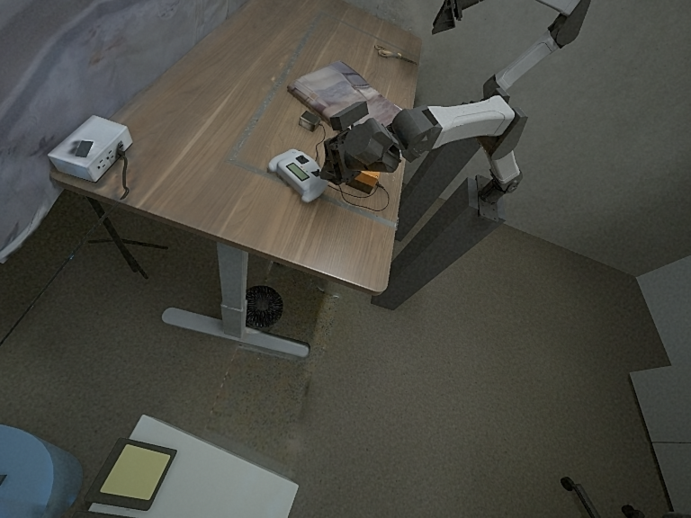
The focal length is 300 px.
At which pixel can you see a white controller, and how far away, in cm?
(293, 164), 75.7 cm

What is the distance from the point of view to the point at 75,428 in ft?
3.485

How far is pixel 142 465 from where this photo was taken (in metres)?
0.853

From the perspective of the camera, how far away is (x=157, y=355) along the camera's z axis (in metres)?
1.246

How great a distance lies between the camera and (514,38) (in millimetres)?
1441

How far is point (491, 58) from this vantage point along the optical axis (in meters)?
1.523

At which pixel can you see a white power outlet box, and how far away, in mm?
[74, 151], 586 mm

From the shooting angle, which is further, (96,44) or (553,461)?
(553,461)

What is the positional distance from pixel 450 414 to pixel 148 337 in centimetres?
145.3

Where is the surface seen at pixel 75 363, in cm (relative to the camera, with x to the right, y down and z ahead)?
(-104.1, 40.4, 115.1)

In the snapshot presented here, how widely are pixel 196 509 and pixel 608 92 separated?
2.480m

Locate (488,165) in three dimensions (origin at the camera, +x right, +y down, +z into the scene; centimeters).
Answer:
(95.9, -63.2, 201.0)

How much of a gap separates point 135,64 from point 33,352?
1.138m

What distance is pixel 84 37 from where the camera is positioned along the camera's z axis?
57.2 centimetres

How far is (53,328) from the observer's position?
118.4 cm

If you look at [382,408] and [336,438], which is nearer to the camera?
[336,438]

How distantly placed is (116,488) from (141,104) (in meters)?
1.024

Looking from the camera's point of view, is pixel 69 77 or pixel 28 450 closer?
pixel 69 77

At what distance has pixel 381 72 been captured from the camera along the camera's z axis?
1.216 metres
